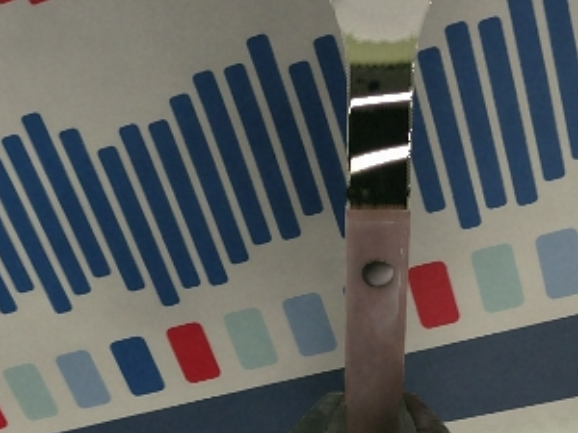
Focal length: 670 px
Q1. Would the surface at (509, 407) be more than 20 inches from the camera in this shot?
Options: Yes | No
A1. No

Q2. What is the depth value of the surface at (338, 231)?
Options: 14 inches | 7 inches | 4 inches
A2. 7 inches

Q3. farther from camera: the surface at (395, 212) or the surface at (106, 306)?
Options: the surface at (395, 212) | the surface at (106, 306)
A3. the surface at (106, 306)

